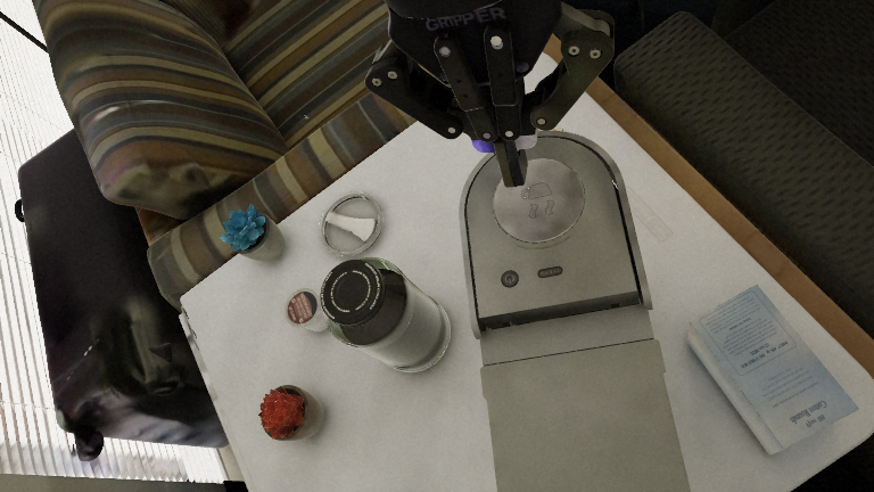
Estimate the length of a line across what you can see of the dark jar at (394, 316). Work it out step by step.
Physical span: about 8.3 cm
Endpoints: (369, 354), (415, 285)
Span in pixels = sqrt((415 - 369)^2 + (354 - 285)^2) = 83 px
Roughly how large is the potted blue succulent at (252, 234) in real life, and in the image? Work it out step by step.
Physical span: about 8.2 cm
Endpoints: (231, 218), (279, 255)
Span in pixels = sqrt((279 - 231)^2 + (255 - 218)^2) = 61 px
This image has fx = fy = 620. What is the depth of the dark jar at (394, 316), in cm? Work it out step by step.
Depth = focal length * physical span / span in pixels = 620 * 8.3 / 83 = 62.0 cm
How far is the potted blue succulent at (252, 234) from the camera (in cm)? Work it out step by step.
Depth = focal length * physical span / span in pixels = 620 * 8.2 / 61 = 83.3 cm
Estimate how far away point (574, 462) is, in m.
0.362
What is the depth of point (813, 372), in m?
0.524
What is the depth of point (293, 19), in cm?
135.7
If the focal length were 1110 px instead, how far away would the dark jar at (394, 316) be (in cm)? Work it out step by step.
Depth = focal length * physical span / span in pixels = 1110 * 8.3 / 83 = 111.0 cm
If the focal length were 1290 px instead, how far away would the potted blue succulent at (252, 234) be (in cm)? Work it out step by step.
Depth = focal length * physical span / span in pixels = 1290 * 8.2 / 61 = 173.4 cm
